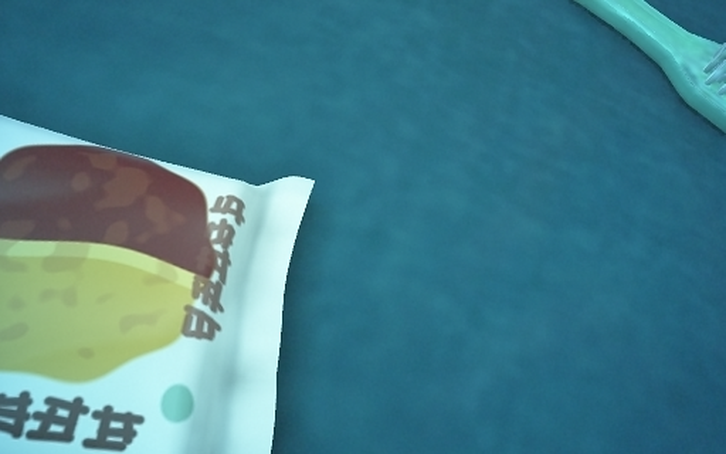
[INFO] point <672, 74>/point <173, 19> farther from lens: point <672, 74>
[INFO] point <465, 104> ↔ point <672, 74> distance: 9.1 centimetres
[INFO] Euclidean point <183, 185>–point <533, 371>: 10.3 centimetres
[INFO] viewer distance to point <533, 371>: 16.0 centimetres
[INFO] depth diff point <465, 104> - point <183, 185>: 6.6 centimetres
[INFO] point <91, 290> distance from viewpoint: 11.7 centimetres
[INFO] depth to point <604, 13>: 23.4 centimetres
